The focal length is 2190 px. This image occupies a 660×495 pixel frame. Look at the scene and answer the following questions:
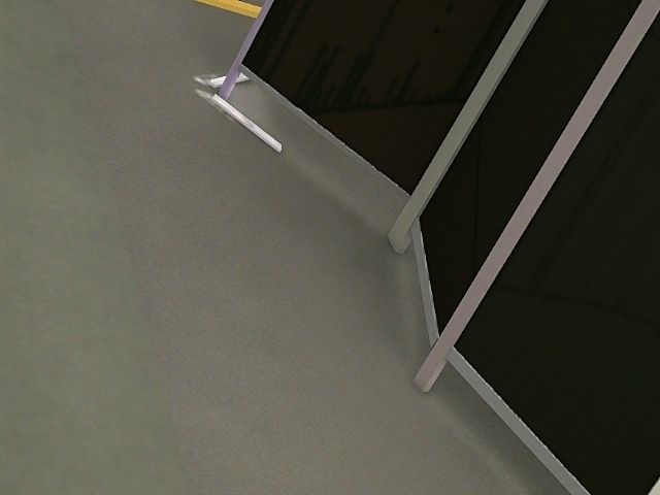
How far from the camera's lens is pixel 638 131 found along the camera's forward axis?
12.901 ft

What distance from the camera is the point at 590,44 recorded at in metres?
4.065

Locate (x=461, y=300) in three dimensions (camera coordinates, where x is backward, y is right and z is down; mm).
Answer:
(-4251, 255, 103)

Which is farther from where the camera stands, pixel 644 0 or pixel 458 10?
pixel 458 10

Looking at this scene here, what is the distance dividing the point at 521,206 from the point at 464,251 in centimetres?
24.7

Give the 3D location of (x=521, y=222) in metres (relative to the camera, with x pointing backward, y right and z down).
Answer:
(-4.121, 0.360, -0.047)

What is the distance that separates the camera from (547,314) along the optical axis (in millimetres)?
4120

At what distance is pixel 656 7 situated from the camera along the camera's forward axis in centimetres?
386.7

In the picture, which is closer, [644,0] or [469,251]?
[644,0]

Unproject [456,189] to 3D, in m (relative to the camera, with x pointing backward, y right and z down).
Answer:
(-4.498, 0.259, -0.120)

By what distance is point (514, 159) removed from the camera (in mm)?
4243

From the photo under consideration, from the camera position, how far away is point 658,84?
3.892 m

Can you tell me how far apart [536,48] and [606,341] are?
2.115 ft

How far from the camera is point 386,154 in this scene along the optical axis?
4.694 meters

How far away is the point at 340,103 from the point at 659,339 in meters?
1.061

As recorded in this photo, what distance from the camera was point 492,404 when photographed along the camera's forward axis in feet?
13.877

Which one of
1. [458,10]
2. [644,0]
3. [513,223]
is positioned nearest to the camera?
[644,0]

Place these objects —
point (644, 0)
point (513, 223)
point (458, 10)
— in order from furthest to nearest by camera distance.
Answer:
point (458, 10), point (513, 223), point (644, 0)

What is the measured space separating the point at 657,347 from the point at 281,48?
4.000 feet

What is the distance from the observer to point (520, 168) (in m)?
4.191

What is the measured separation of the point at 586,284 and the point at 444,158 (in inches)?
25.26

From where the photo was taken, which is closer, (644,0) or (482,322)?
(644,0)

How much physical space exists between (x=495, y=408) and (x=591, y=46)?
722 millimetres
